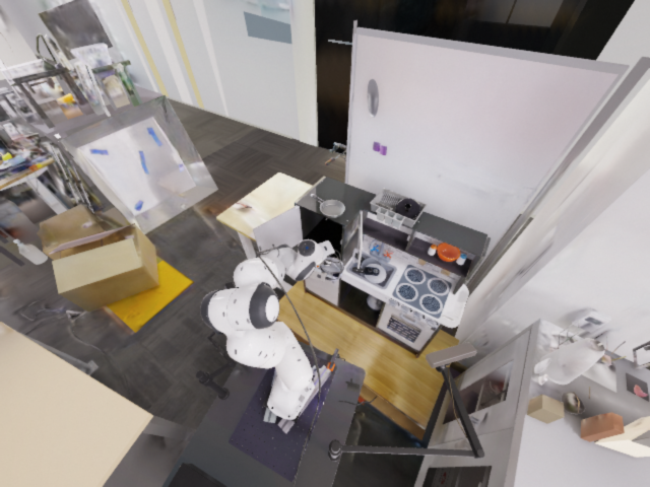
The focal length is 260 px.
depth of the big open carton at (105, 274):
2151 mm
distance from camera to the cabinet door at (491, 406):
1128 mm
the spot at pixel (424, 242) depth from viewpoint:
1387 mm
lens-to-brown box at (590, 428) distance:
817 mm
